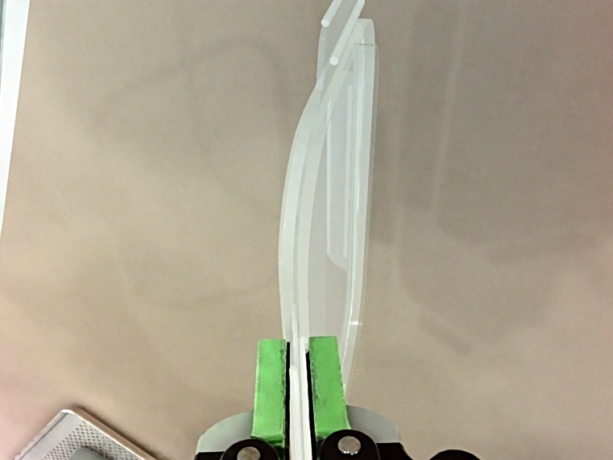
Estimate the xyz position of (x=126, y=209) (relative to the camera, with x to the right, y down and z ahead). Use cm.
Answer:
(-13.2, -1.5, 41.7)

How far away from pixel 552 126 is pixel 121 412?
0.533 meters

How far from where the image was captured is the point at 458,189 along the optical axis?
32.1cm

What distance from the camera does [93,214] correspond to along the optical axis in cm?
43.2

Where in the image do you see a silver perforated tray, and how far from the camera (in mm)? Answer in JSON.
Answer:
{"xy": [66, 419], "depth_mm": 673}

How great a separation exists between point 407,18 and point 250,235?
0.600ft

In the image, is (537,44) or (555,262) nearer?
(537,44)

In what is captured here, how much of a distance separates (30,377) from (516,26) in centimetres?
61.4

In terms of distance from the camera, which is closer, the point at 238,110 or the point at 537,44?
the point at 537,44

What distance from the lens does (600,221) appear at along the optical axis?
30.6 centimetres

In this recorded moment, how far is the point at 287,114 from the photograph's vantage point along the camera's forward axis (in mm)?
325

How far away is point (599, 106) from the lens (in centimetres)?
27.0

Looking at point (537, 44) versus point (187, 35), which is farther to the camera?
point (187, 35)

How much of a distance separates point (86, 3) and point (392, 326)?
284 millimetres

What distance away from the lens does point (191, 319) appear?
0.476m

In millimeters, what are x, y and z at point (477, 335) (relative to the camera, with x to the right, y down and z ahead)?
(116, 72, 386)

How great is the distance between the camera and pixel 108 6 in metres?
0.318

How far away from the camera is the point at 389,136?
314mm
